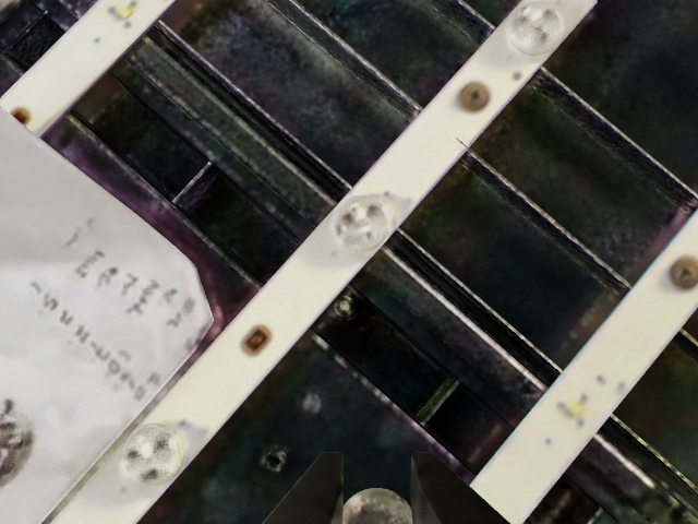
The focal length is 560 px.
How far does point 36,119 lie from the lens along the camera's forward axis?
0.511ft

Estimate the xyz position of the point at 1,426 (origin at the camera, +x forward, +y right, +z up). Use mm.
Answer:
(141, -88, -41)

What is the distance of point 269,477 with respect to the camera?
0.491ft

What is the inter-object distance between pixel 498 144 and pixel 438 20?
44 mm

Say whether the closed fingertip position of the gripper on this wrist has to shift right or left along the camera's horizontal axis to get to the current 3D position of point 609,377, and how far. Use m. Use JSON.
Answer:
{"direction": "right", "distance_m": 0.065}

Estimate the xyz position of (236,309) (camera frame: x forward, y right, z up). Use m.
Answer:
(0.155, -0.031, -0.013)

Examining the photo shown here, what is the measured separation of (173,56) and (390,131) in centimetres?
7.2

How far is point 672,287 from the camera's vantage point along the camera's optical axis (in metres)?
0.15

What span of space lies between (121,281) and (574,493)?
142 mm

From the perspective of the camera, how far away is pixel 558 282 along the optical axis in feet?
0.54

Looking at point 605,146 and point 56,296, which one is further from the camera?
point 605,146

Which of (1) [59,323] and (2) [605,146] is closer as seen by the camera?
(1) [59,323]

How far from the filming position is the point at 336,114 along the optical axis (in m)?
0.17

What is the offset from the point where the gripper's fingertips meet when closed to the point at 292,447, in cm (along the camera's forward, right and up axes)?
(4.2, -2.0, -0.8)

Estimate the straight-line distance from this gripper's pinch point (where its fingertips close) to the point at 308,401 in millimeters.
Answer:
46

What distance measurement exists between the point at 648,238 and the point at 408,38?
0.310ft

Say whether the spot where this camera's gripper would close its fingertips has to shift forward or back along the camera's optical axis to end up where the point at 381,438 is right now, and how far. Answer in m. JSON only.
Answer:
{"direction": "forward", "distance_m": 0.043}

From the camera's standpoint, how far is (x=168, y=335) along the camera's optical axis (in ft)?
0.48

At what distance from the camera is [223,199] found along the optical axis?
0.562 feet

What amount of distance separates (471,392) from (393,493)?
0.05 metres

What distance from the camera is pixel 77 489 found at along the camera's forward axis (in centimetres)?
14.9

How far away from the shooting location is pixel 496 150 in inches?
6.66

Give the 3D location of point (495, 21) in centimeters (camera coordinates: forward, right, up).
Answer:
(17.4, 4.6, 7.5)
